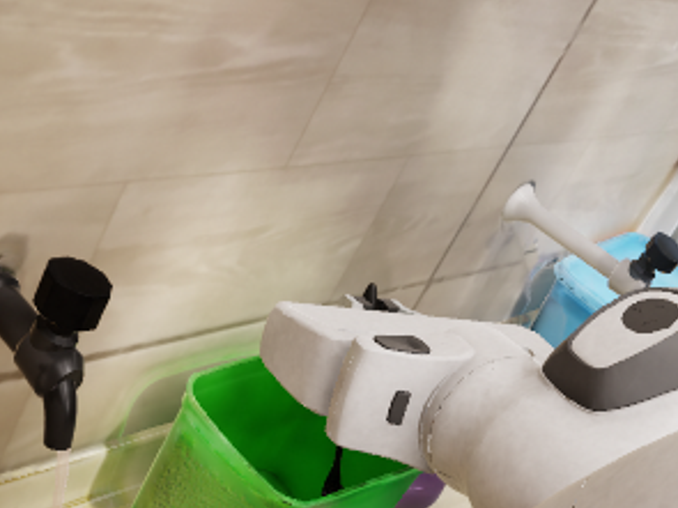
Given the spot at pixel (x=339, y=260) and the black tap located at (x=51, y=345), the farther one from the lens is the spot at pixel (x=339, y=260).
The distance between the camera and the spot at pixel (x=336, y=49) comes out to 83 centimetres.
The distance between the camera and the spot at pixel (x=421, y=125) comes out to 97 centimetres.
